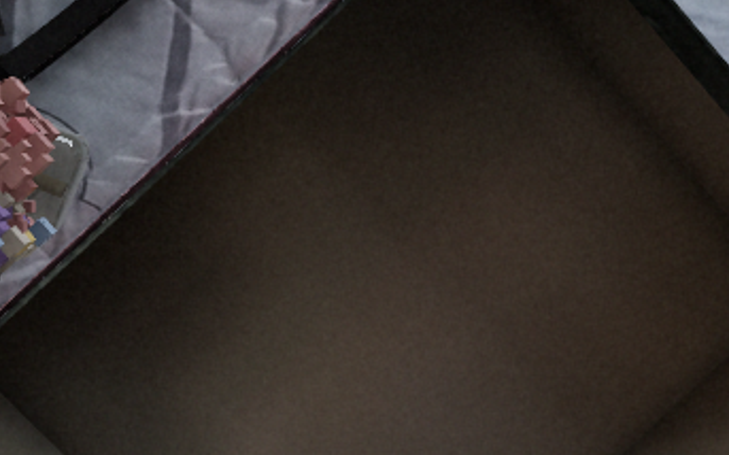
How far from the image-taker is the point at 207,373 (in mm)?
263

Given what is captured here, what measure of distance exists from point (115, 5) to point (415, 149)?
0.452ft

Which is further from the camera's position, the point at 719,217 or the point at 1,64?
the point at 719,217

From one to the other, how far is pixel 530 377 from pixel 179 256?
0.531 feet

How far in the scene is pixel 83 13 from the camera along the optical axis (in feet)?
0.72

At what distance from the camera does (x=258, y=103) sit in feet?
0.82

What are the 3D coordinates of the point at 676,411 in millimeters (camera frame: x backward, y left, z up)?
(-320, -130, -77)

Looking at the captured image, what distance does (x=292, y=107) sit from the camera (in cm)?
25.4

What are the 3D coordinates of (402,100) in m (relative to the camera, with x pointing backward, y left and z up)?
(-0.266, -0.013, 0.054)

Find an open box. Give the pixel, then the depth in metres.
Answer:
[487, 256], 0.288 metres

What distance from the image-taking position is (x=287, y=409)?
27.6cm

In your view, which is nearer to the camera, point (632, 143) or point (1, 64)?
point (1, 64)

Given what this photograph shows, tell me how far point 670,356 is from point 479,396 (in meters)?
0.09

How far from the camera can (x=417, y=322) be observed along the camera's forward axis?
0.934ft

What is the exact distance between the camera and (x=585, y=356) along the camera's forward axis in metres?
0.31

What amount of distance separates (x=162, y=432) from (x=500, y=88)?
204mm

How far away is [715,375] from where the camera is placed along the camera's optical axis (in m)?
0.32
